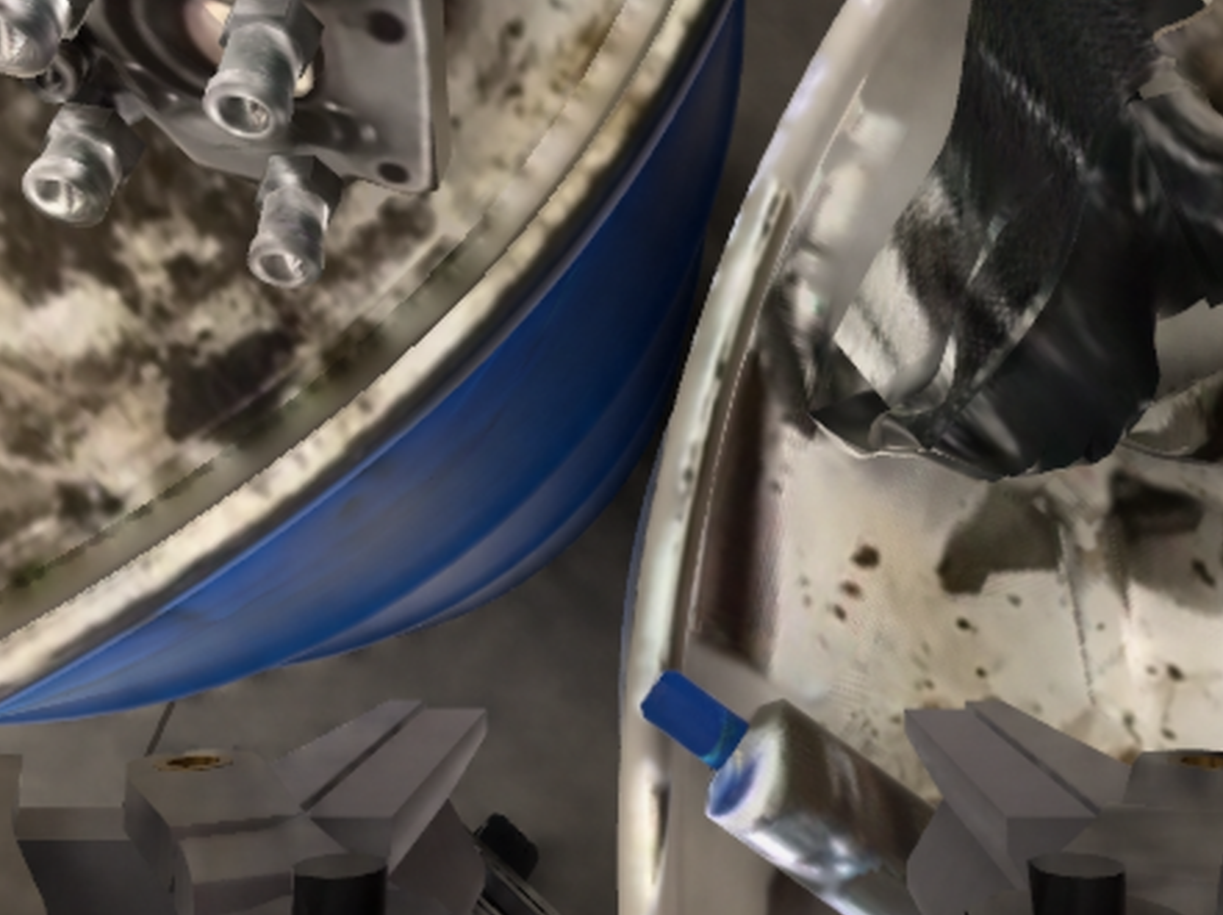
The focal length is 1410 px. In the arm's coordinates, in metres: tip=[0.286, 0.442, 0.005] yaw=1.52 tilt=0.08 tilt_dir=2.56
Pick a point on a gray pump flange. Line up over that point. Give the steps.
Gray pump flange: pixel (245, 4)
Where the gripper would land: (676, 726)
Offset right in the picture ≈ -0.068 m
Offset up in the picture ≈ 0.113 m
Picture right, in the arm's axes = (cos(yaw), sin(yaw)) = (cos(1.52), sin(1.52)) = (0.051, 0.999)
Picture up, in the arm's axes = (-sin(yaw), cos(yaw)) = (-0.999, 0.051)
Move = offset right · picture right + offset up · picture up = -0.068 · (0.051, 0.999) + 0.113 · (-0.999, 0.051) = (-0.116, -0.062) m
Goal = tip + move = (0.286, 0.442) + (-0.116, -0.062) = (0.170, 0.380) m
Length of the move = √((-0.116)² + (-0.062)²) = 0.132 m
Lined up already (within 0.02 m)? 0.132 ≥ 0.02, so no
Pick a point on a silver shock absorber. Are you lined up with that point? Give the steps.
Silver shock absorber: pixel (830, 847)
Where the gripper would land: (676, 726)
Offset right in the picture ≈ 0.026 m
Offset up in the picture ≈ -0.020 m
Picture right, in the arm's axes = (cos(yaw), sin(yaw)) = (cos(1.52), sin(1.52)) = (0.051, 0.999)
Picture up, in the arm's axes = (-sin(yaw), cos(yaw)) = (-0.999, 0.051)
Move = offset right · picture right + offset up · picture up = 0.026 · (0.051, 0.999) + (-0.020) · (-0.999, 0.051) = (0.021, 0.025) m
Goal = tip + move = (0.286, 0.442) + (0.021, 0.025) = (0.307, 0.467) m
Length of the move = √(0.021² + 0.025²) = 0.033 m
Lined up (within 0.02 m)? 0.033 ≥ 0.02, so no
